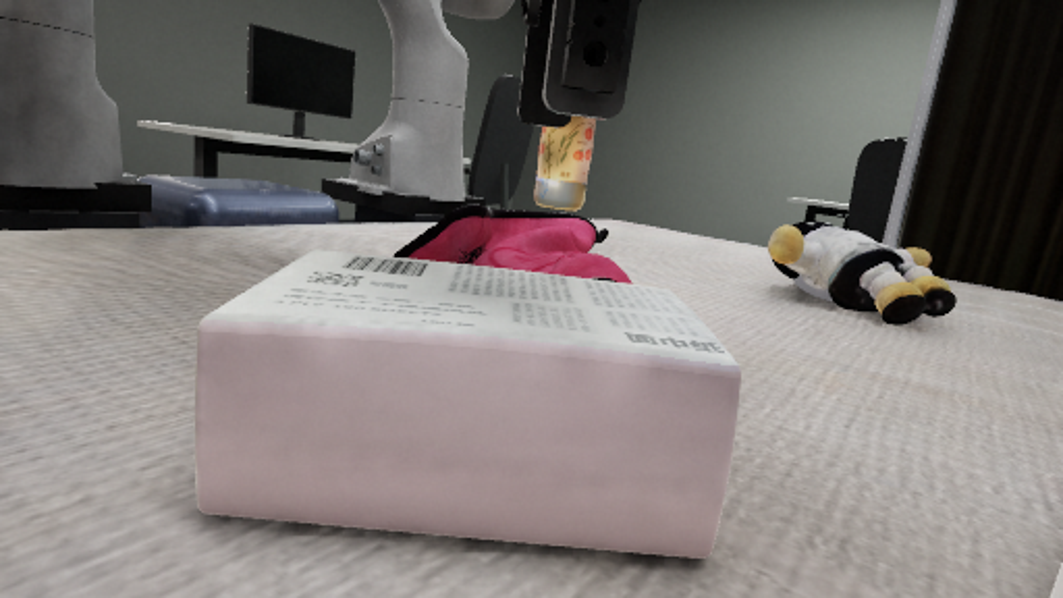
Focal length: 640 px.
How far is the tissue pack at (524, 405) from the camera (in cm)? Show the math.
Physical size ≈ 13.4 cm
Edges: (195, 375), (736, 425)
Apparent size = √((736 - 195)² + (425 - 375)²) = 543 px
Distance from the camera = focal length · physical size / apparent size = 640 · 13.4 / 543 = 15.8 cm
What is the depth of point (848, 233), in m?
0.593
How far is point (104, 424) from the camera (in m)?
0.207
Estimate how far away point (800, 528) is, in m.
0.196
